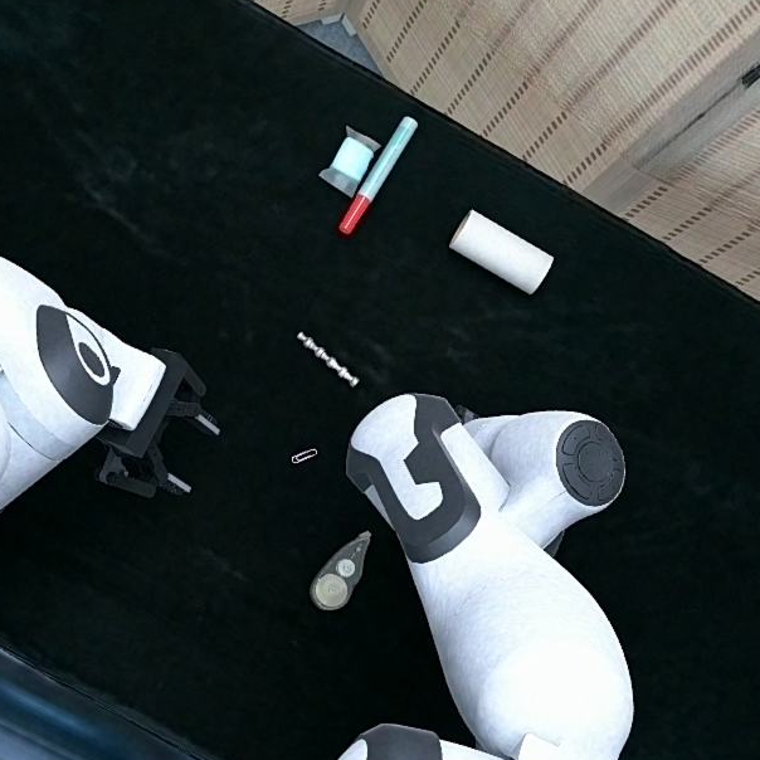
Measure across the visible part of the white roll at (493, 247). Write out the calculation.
Actual size ≈ 10.4 cm
Endpoints: (459, 227), (544, 277)
Size in pixels = sqrt((544 - 459)^2 + (277 - 227)^2) = 99 px
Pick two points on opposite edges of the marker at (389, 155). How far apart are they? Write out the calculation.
Actual size ≈ 10.3 cm
Endpoints: (365, 196), (412, 118)
Size in pixels = sqrt((412 - 365)^2 + (196 - 118)^2) = 91 px
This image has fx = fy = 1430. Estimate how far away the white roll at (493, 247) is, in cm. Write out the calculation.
Depth = focal length * actual size / size in pixels = 1430 * 10.4 / 99 = 150.2 cm
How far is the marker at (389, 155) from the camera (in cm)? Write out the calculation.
Depth = focal length * actual size / size in pixels = 1430 * 10.3 / 91 = 161.9 cm
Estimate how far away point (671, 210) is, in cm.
186.9
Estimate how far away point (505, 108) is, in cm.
201.7
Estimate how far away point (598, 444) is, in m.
1.128
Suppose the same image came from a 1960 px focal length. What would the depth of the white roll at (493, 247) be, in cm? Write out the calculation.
Depth = focal length * actual size / size in pixels = 1960 * 10.4 / 99 = 205.9 cm
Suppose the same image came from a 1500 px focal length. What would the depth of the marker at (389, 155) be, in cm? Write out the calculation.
Depth = focal length * actual size / size in pixels = 1500 * 10.3 / 91 = 169.8 cm
